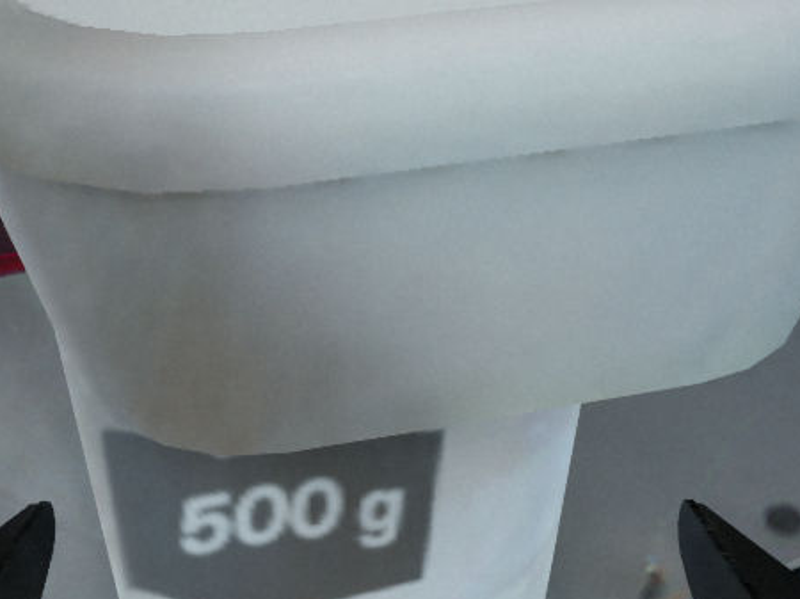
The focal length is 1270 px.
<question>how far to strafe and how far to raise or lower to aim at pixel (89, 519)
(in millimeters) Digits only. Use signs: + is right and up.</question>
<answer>[-65, -65]</answer>
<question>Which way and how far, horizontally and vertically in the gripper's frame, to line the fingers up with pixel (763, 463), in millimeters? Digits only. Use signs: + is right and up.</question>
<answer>[97, -60]</answer>
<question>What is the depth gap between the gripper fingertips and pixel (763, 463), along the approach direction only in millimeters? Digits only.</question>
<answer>114</answer>
